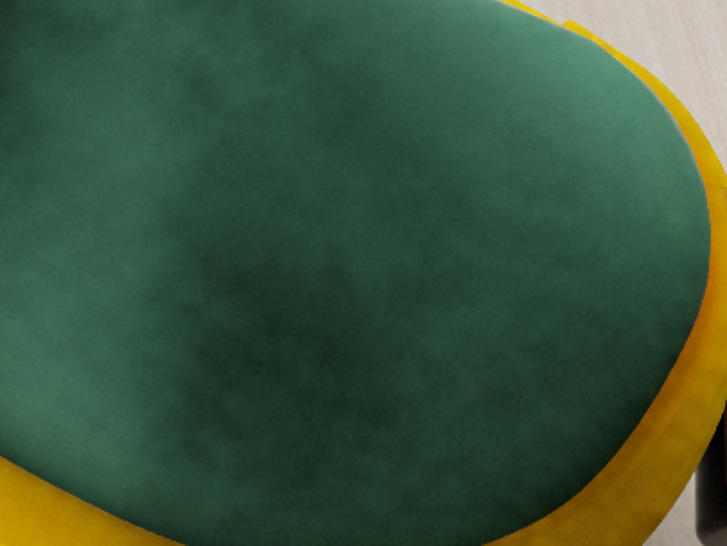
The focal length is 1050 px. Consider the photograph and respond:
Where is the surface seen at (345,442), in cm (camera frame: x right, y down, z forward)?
(-0.1, 1.5, 9.6)

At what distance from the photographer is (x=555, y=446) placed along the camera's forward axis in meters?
0.111

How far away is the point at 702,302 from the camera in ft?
0.454

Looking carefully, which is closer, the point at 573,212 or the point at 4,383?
the point at 4,383

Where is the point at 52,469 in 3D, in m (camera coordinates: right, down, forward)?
(-0.025, 0.016, 0.091)

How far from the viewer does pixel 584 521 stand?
112 millimetres

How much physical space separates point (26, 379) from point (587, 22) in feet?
0.932

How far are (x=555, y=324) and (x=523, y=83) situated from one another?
38mm

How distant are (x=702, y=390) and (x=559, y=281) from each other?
2.7cm

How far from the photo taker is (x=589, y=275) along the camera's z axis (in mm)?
118

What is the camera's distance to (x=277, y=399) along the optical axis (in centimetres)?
9.4

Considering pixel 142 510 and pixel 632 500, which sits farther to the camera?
pixel 632 500

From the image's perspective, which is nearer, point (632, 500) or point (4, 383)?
point (4, 383)

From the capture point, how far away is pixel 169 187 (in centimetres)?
10.4

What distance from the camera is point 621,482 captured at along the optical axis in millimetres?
117

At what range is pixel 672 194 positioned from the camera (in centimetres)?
13.3

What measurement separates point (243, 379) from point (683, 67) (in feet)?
0.915
